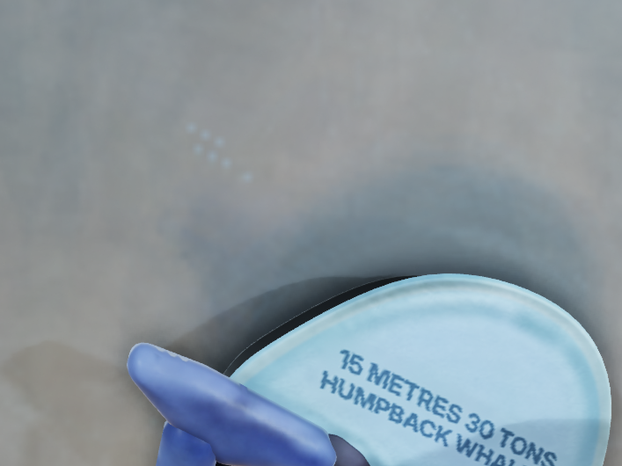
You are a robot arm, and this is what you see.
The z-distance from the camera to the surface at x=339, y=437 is 13.0cm.
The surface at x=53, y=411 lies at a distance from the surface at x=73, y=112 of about 4.8cm.
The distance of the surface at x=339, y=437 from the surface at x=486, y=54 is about 5.2cm.
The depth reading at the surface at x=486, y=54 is 10.6cm.
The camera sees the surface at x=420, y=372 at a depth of 12.3cm.
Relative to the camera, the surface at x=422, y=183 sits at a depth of 11.7cm.
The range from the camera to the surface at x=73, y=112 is 11.3cm.
